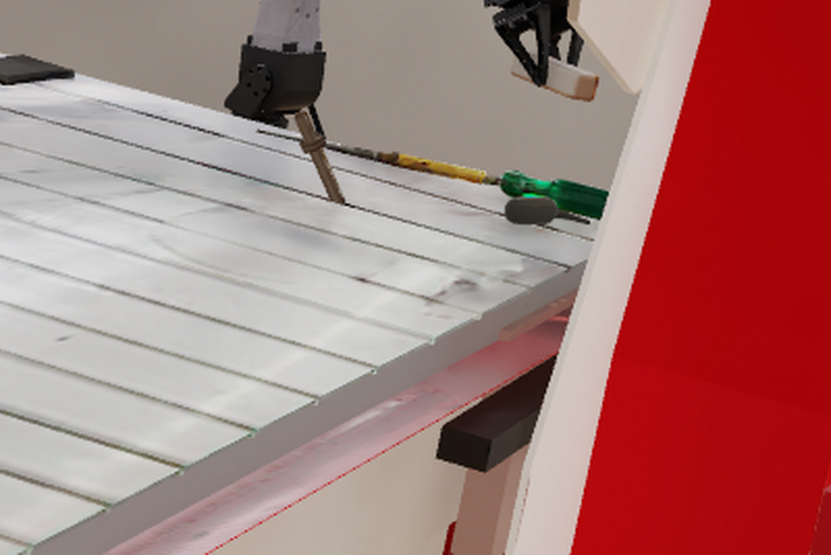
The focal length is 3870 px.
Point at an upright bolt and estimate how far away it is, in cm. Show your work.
Pixel: (325, 171)
Edge pixels: (302, 110), (332, 201)
Span in the image = √((332 − 302)² + (201 − 110)²) = 96 px
Physical span ≈ 8.9 cm
Depth = focal length × physical span / span in the image = 3870 × 8.9 / 96 = 358.8 cm
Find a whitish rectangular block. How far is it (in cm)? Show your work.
Pixel: (580, 88)
Edge pixels: (548, 73), (595, 91)
Span in the image = √((595 − 548)² + (91 − 73)²) = 50 px
Physical span ≈ 5.0 cm
Depth = focal length × physical span / span in the image = 3870 × 5.0 / 50 = 387.0 cm
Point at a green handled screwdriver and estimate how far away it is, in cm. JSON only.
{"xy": [572, 196], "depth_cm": 356.5}
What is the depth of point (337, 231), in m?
3.350
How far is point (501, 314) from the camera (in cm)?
324.1
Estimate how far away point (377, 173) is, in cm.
360.0
